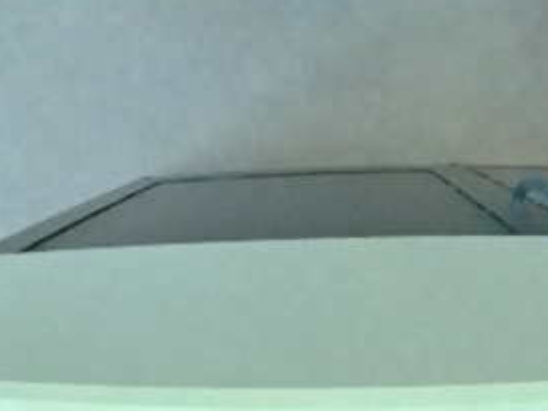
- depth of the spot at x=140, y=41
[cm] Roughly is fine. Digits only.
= 61
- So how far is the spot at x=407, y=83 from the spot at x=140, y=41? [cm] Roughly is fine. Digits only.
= 30
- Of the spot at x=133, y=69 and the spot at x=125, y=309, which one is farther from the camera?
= spot at x=133, y=69
